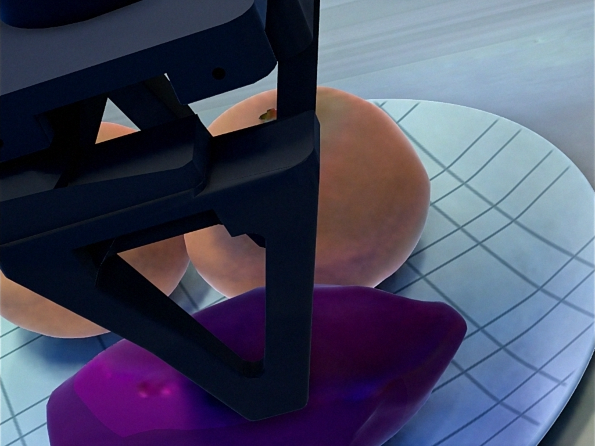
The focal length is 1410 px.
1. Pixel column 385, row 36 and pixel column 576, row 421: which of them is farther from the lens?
pixel column 385, row 36
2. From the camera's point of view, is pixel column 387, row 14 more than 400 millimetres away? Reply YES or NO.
YES
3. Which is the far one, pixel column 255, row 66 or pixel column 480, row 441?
pixel column 480, row 441
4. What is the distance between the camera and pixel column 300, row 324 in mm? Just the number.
300
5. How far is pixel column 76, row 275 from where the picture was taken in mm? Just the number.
279
